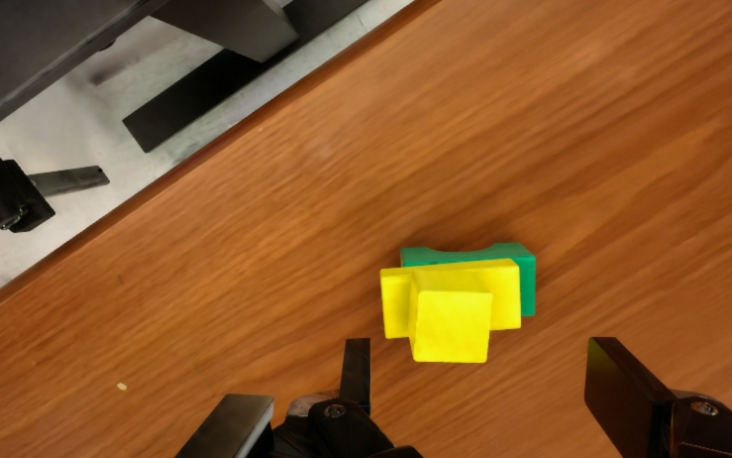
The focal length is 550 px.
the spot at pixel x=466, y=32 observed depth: 0.263m
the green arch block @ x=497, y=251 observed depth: 0.265m
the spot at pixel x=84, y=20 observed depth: 0.240m
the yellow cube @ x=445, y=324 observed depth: 0.212m
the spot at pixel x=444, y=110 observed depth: 0.270m
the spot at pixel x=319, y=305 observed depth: 0.290m
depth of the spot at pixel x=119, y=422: 0.304m
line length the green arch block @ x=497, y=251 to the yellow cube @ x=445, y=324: 0.068m
